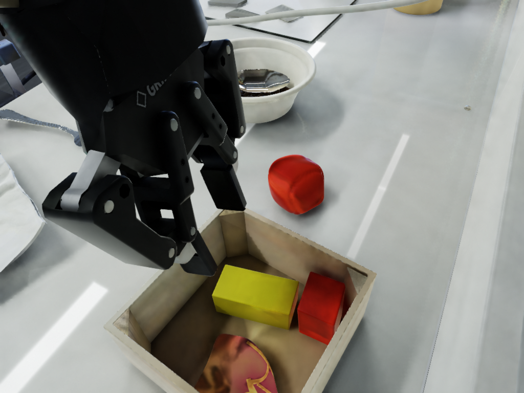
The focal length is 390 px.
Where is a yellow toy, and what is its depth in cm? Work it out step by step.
Pixel: (268, 293)
Edges: (215, 285), (295, 306)
Span in the image = √((295 − 215)² + (306 − 285)²) = 83 px
Physical span ≈ 6.3 cm
Depth = focal length × physical span ÷ span in the image = 390 × 6.3 ÷ 83 = 29.6 cm
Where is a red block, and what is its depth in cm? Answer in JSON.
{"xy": [319, 313], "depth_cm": 27.1}
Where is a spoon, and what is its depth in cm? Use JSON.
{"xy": [246, 79], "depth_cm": 50.7}
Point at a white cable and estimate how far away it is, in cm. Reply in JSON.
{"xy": [404, 3], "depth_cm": 42.7}
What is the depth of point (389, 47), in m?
0.607
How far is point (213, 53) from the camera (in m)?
0.213
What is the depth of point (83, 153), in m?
0.461
